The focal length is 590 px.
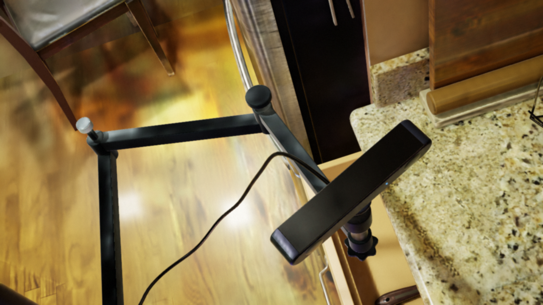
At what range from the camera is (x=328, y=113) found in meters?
1.097

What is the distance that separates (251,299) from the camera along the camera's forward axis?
1.868m

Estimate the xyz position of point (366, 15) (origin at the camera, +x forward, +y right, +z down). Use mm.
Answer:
(880, 142, -206)

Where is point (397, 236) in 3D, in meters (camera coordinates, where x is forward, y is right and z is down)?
(0.930, 0.199, 0.133)

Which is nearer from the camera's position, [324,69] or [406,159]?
[406,159]

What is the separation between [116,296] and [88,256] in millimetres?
1469

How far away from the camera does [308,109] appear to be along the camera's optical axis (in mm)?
1082

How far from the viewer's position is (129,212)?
2.133 metres

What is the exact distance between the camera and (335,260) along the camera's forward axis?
3.141ft

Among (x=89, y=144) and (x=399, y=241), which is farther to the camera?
(x=399, y=241)

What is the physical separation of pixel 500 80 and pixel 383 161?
1.717 feet

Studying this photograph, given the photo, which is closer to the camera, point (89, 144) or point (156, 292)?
point (89, 144)

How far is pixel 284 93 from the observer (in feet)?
3.353

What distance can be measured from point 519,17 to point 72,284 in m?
1.685

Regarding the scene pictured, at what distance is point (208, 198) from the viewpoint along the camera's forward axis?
209.4 cm

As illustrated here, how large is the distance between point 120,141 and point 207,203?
1318mm

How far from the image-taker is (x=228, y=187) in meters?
2.103
